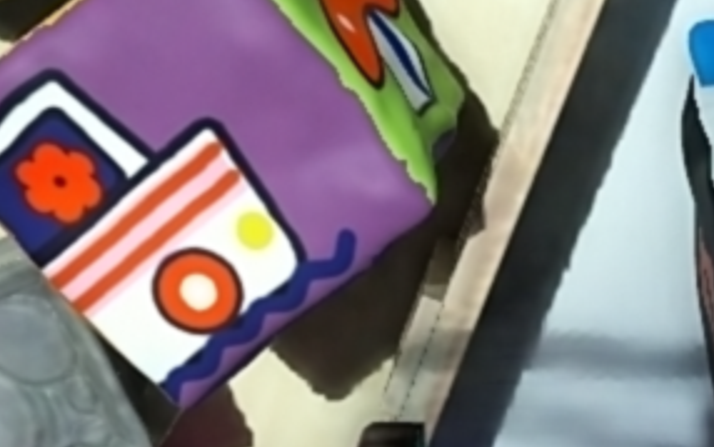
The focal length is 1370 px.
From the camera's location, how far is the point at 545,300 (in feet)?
1.193

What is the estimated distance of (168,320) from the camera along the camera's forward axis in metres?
0.287

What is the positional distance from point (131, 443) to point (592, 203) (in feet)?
0.428

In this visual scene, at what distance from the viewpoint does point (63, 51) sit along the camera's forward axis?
0.901 feet

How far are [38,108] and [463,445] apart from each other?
0.159 meters

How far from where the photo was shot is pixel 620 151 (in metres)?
0.350

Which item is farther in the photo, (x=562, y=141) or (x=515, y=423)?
(x=515, y=423)

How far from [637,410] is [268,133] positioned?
15.0 centimetres

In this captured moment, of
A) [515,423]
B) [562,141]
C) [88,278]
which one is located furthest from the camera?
[515,423]

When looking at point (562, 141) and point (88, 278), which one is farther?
point (562, 141)

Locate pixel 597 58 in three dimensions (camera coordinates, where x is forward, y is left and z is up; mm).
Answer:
(345, -61, 42)

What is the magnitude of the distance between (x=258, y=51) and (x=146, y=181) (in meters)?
0.036

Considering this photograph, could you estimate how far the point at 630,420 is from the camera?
370mm

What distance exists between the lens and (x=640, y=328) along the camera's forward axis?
1.188ft

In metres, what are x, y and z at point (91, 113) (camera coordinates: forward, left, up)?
(0.278, 0.051, 0.021)

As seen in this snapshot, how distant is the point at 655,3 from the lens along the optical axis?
1.113 ft

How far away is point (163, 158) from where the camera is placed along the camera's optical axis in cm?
27.8
